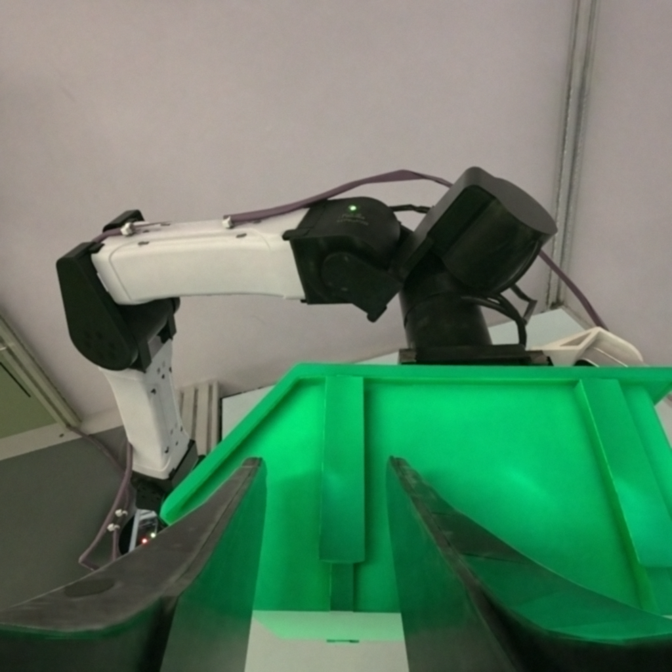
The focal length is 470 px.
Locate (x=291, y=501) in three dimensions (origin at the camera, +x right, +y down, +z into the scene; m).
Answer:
(-0.014, 0.054, 0.154)

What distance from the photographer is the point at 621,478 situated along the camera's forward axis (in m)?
0.145

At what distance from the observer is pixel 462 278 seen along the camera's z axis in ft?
1.042

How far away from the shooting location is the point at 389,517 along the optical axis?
13.5 centimetres

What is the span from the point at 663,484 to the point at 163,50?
750 millimetres

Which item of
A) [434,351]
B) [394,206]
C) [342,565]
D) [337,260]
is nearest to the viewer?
[342,565]

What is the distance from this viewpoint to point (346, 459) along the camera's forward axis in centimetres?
14.9

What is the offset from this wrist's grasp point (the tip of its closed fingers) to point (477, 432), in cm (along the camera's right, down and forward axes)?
(5.2, 0.2, 3.2)

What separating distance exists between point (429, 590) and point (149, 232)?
1.228 feet

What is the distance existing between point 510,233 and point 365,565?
0.220 m

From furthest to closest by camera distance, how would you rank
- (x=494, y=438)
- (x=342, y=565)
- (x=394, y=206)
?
(x=394, y=206)
(x=494, y=438)
(x=342, y=565)

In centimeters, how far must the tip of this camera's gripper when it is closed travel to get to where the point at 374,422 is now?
3.8

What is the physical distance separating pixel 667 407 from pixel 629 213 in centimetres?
30.5

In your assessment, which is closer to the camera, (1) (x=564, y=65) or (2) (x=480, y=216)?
(2) (x=480, y=216)

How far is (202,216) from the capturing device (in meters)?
0.788

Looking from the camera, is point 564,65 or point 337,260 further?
point 564,65

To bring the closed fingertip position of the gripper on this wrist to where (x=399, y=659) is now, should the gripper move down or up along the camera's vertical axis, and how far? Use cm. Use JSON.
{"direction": "down", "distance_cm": 32.7}

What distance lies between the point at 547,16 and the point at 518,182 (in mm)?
249

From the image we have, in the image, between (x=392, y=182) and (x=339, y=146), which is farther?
(x=392, y=182)

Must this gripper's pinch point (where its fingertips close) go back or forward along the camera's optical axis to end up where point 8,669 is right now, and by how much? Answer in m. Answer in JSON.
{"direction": "back", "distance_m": 0.105}

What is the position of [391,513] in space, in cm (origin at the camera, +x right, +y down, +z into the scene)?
(1.5, 4.9, 13.2)

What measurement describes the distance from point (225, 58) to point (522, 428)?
0.696 metres

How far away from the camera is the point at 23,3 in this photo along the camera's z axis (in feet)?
1.968

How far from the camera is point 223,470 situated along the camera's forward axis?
0.160 m

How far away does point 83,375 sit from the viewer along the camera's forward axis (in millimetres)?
917

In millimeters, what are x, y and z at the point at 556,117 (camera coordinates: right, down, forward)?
(374, -371, 803)

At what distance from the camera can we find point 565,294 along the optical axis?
0.989 meters
